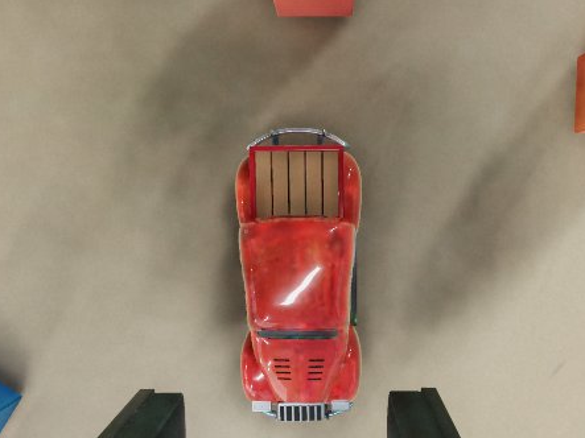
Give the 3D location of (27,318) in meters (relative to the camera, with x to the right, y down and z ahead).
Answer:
(-0.116, 0.044, 0.211)

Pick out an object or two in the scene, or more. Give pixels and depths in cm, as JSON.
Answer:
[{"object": "red toy car", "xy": [293, 256], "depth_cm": 15.6}]

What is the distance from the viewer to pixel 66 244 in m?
0.207

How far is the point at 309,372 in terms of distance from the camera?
0.173 meters

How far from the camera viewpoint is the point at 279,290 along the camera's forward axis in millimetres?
158

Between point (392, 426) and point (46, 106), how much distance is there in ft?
0.611

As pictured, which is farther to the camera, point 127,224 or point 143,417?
point 127,224

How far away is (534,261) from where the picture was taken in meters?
0.192

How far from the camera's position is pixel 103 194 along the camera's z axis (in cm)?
20.4

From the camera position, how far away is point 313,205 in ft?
0.565

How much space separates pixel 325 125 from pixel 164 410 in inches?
4.87

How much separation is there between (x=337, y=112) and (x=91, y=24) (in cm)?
10.9

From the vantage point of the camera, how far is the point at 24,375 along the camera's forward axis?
0.697 ft

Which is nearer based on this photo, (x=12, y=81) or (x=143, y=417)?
(x=143, y=417)

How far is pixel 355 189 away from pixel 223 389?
0.109 m

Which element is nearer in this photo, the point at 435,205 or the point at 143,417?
the point at 143,417

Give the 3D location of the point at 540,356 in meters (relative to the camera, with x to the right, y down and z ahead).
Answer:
(0.110, 0.061, 0.194)

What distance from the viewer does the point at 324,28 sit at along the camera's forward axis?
19.3 centimetres
